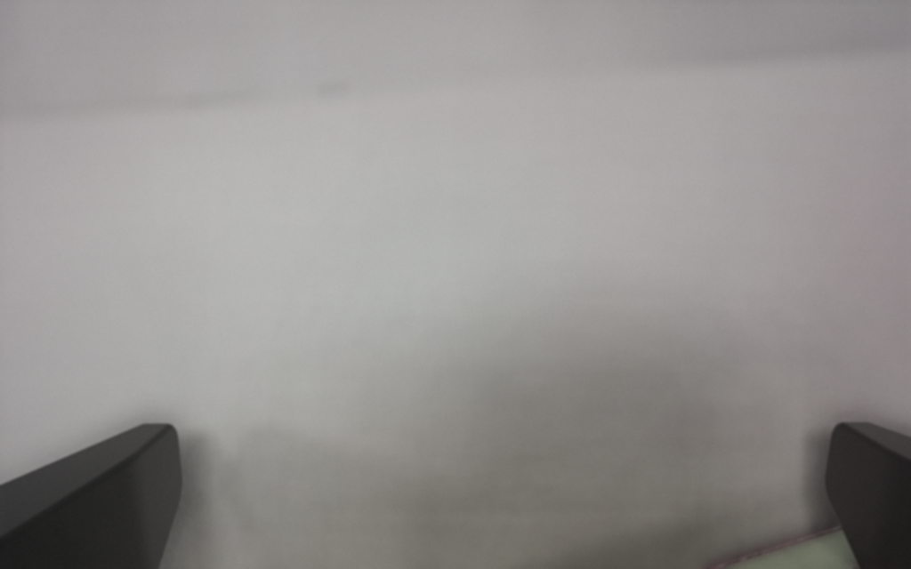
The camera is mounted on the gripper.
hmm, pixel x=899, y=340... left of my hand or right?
Right
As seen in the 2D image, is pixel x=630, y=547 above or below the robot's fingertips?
Below
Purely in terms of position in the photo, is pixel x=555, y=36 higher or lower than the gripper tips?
Higher
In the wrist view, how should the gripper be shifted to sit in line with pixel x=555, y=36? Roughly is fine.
Right: 1 cm / up: 5 cm
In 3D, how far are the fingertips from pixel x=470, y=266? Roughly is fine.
3 cm
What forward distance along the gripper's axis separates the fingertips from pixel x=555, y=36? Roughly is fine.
3 cm
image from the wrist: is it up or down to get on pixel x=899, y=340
Up
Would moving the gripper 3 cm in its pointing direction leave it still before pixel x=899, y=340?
No
